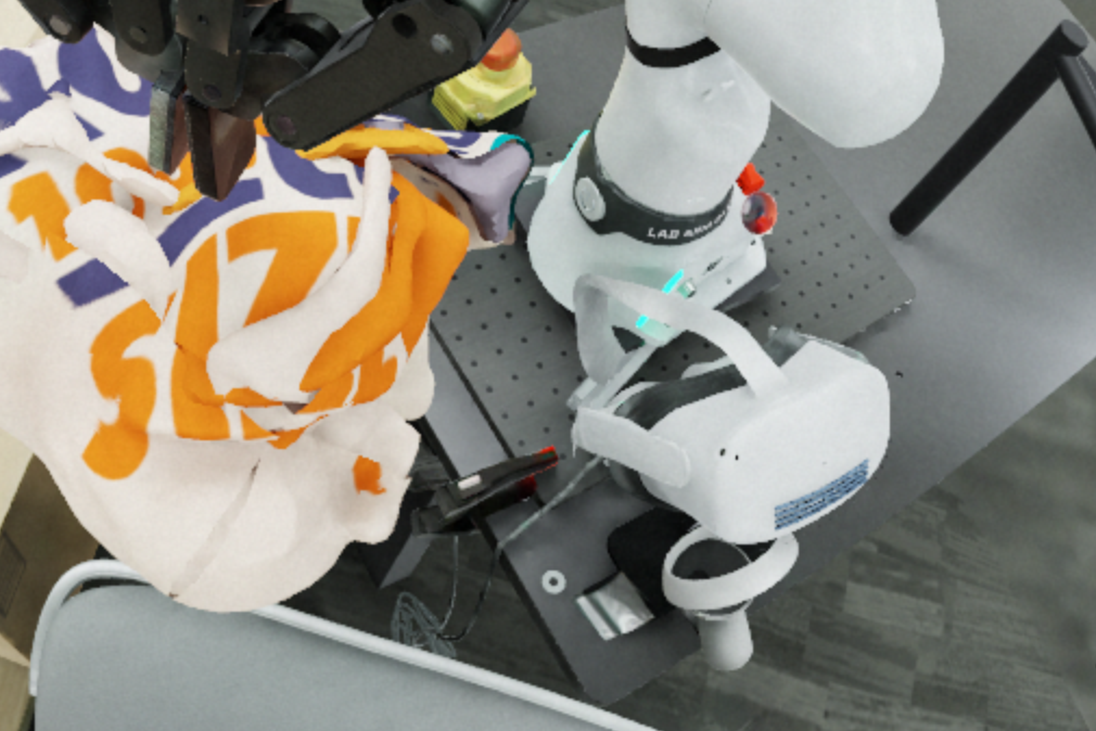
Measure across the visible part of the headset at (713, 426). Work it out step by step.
Physical size ≈ 12.7 cm
Opposite edges: (690, 513), (741, 325)
Apparent size = √((741 − 690)² + (513 − 325)²) = 195 px
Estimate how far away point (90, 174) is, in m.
0.28
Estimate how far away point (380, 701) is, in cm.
46.4
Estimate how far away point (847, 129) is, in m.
0.57
